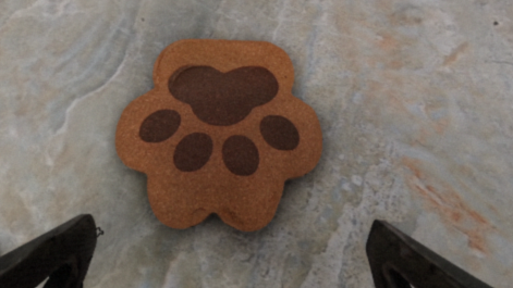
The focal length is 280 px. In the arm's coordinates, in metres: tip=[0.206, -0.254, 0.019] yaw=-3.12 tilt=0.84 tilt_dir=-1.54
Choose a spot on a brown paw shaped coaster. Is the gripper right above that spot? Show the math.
Brown paw shaped coaster: at (236, 121)
Going straight down, the gripper lands at: (232, 234)
Offset right in the picture ≈ 0.001 m
Offset up in the picture ≈ 0.062 m
Picture right, in the arm's axes = (cos(yaw), sin(yaw)) = (cos(-3.12), sin(-3.12)) = (-1.000, -0.022)
Picture up, in the arm's axes = (-sin(yaw), cos(yaw)) = (0.022, -1.000)
Move = offset right × picture right + offset up × picture up = 0.001 × (-1.000, -0.022) + 0.062 × (0.022, -1.000) = (0.000, -0.062) m
New position = tip + move = (0.206, -0.254) + (0.000, -0.062) = (0.206, -0.316) m
Length of the move = √(0.000² + (-0.062)²) = 0.062 m
Lined up (within 0.02 m)? 0.062 ≥ 0.02, so no
